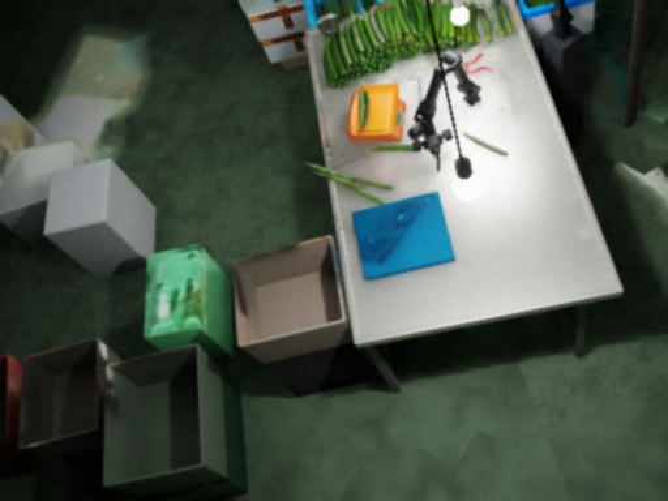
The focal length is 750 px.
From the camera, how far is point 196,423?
12.345 feet

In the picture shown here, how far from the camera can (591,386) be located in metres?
3.652

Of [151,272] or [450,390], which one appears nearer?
[450,390]

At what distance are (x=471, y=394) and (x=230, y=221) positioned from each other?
1.849 m

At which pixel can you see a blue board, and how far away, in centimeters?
(393, 242), 333.5 centimeters

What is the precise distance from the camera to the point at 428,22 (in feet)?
12.387

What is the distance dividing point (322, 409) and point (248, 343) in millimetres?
824

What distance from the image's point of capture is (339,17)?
4069 millimetres

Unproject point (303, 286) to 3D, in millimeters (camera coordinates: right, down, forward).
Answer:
(-150, 176, 3685)

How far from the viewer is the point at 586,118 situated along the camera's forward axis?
436.6 cm

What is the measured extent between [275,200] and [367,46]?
1267 millimetres

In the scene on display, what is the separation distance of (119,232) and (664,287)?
296.6cm

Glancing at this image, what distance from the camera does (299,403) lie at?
3.998 meters

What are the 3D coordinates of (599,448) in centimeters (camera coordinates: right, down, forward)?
(124.2, 92.5, 351.4)

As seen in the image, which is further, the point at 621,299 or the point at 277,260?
the point at 621,299

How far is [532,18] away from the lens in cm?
386.7

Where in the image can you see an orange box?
(392,131)

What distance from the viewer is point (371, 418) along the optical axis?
3.861 m

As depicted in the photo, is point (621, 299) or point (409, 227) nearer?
point (409, 227)
